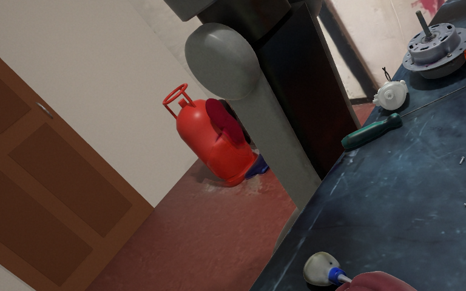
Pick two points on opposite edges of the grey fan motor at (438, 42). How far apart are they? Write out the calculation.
True span: about 8.4 cm
Edges: (429, 78), (444, 23)
Span in the image = sqrt((444 - 429)^2 + (78 - 23)^2) = 57 px
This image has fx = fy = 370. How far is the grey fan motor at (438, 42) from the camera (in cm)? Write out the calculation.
Distance from the camera = focal length * true span / span in the image = 370 * 8.4 / 57 = 54.5 cm
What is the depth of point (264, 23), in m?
0.631
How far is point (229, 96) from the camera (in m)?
0.665
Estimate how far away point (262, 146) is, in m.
0.796
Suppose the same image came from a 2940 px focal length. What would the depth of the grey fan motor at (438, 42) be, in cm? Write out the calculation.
Distance from the camera = focal length * true span / span in the image = 2940 * 8.4 / 57 = 433.3 cm
